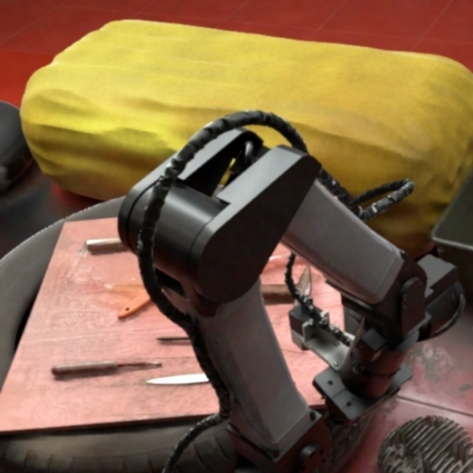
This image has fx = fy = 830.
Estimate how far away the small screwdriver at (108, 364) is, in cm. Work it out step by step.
Real size ≈ 12.7 cm
Edges: (50, 370), (152, 361)
Size in pixels = √((152 − 50)² + (370 − 361)²) = 102 px
Distance from the camera = focal length × real size ÷ size in pixels = 830 × 12.7 ÷ 102 = 103.3 cm
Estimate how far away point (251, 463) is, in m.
0.815
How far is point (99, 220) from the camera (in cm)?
131.5
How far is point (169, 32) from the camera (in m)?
1.704
